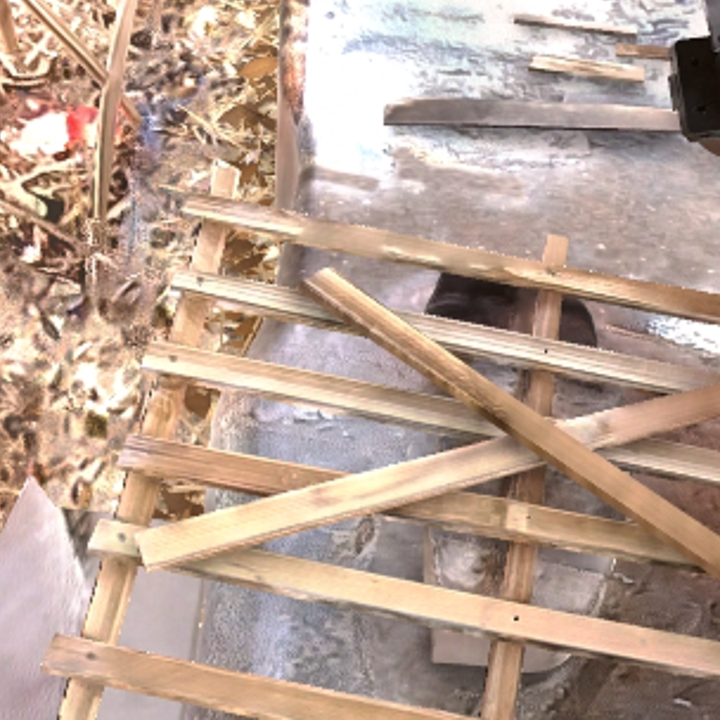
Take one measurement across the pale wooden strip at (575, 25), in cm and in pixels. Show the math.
Real size ≈ 12.5 cm
Endpoints: (514, 18), (636, 33)
Size in the image = √((636 - 514)² + (33 - 18)²) = 123 px
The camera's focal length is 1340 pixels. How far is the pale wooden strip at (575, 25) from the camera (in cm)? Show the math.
Distance = focal length × real size / size in the image = 1340 × 12.5 / 123 = 136.2 cm
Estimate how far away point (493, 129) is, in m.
1.25
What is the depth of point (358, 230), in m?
1.01
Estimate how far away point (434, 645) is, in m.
0.84
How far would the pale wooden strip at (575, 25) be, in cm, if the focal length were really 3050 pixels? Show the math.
Distance = focal length × real size / size in the image = 3050 × 12.5 / 123 = 310.0 cm
